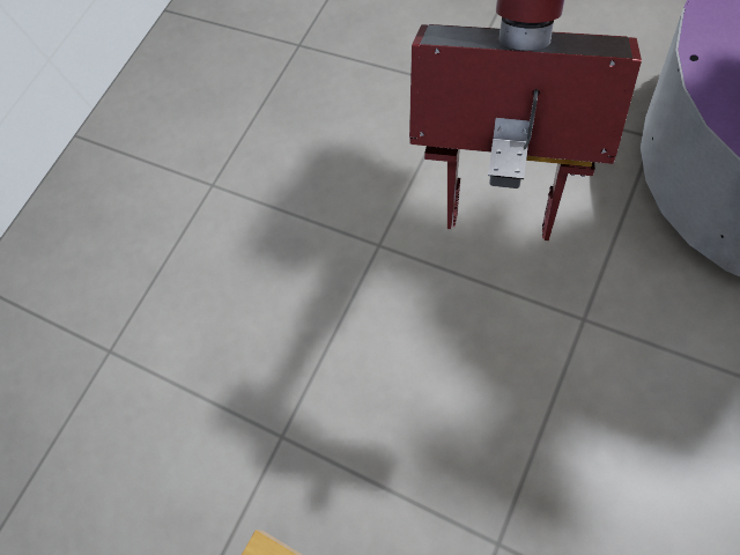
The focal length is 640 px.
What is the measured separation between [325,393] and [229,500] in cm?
24.1

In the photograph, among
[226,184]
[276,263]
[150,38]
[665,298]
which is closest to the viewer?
[665,298]

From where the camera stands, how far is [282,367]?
117.0 cm

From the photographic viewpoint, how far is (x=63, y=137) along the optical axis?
57.69 inches

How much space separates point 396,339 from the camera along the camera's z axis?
1.15 meters

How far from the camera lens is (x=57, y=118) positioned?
4.705ft

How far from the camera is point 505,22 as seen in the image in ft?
1.49

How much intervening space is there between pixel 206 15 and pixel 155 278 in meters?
0.70

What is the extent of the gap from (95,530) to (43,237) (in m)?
0.64

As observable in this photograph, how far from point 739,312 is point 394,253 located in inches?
23.64

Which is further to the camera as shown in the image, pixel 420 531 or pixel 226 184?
pixel 226 184

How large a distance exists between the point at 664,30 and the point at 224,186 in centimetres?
97.1

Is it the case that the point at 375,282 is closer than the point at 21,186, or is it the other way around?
the point at 375,282

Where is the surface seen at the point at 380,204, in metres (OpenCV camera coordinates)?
(0.022, -0.146, 1.271)

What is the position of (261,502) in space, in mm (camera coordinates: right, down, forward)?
(-183, 381, 1080)

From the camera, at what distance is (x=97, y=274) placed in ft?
4.34

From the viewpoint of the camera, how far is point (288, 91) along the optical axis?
4.688ft

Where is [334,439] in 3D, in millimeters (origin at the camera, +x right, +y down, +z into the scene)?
(-61, 281, 1100)

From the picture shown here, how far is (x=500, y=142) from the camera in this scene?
0.50 metres

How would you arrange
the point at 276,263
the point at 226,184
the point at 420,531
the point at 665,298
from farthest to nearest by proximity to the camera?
the point at 226,184, the point at 276,263, the point at 665,298, the point at 420,531

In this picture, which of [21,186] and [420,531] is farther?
[21,186]

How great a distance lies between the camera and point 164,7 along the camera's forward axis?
5.275ft

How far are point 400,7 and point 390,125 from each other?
329 millimetres
